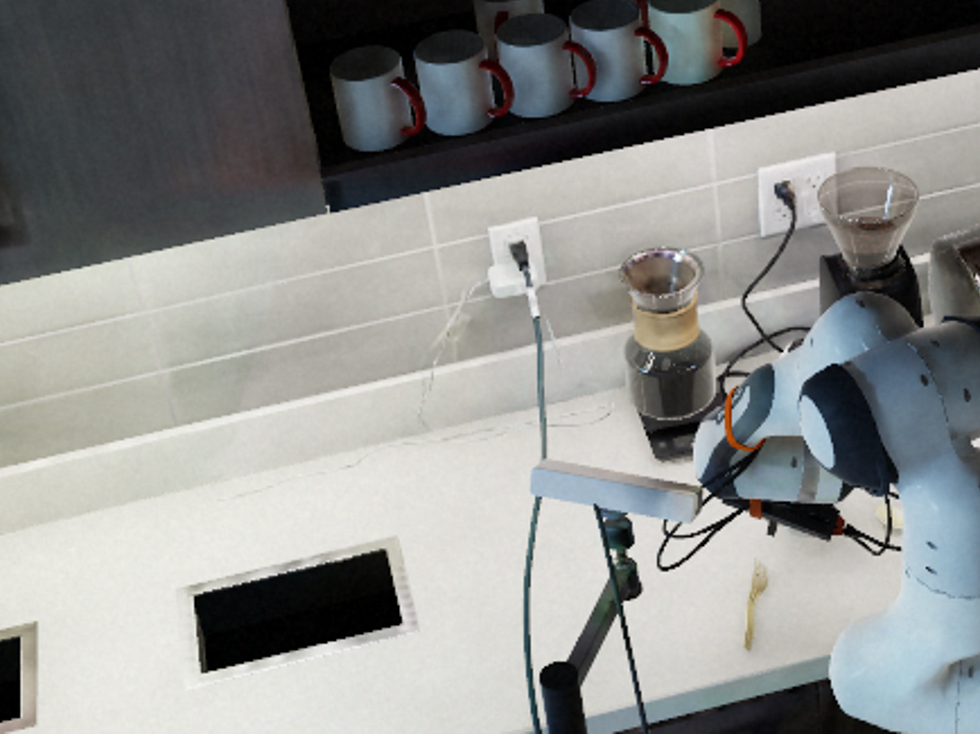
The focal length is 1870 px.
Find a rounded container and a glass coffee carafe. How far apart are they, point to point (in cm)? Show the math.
Rounded container: pixel (951, 260), depth ≈ 263.0 cm
Glass coffee carafe: pixel (685, 373), depth ≈ 259.2 cm
Offset across the image ≈ 40.8 cm
Depth offset = 263.0 - 259.2 = 3.8 cm
Distance = √(offset across the image² + depth offset²) = √(40.8² + 3.8²) = 41.0 cm
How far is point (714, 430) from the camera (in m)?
2.020
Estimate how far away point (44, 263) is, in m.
2.073
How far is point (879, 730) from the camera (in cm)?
237.0
